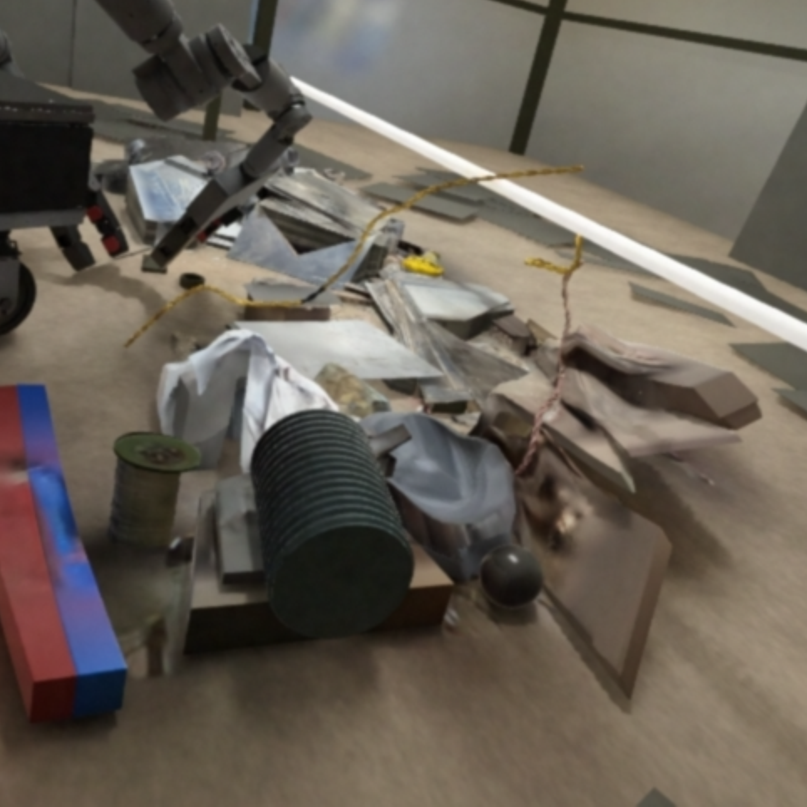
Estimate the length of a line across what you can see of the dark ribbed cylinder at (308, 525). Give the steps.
Physical span ≈ 24.9 cm
Edge pixels: (296, 412), (320, 639)
Span in the image = √((320 − 296)² + (639 − 412)²) = 228 px
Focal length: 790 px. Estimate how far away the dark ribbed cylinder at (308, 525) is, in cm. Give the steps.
Distance from the camera = focal length × physical span ÷ span in the image = 790 × 24.9 ÷ 228 = 86.3 cm
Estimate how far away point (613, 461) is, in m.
1.030
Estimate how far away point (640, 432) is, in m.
1.076
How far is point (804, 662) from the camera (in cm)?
100.6
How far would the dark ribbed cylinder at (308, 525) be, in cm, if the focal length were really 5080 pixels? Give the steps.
Distance from the camera = focal length × physical span ÷ span in the image = 5080 × 24.9 ÷ 228 = 554.8 cm
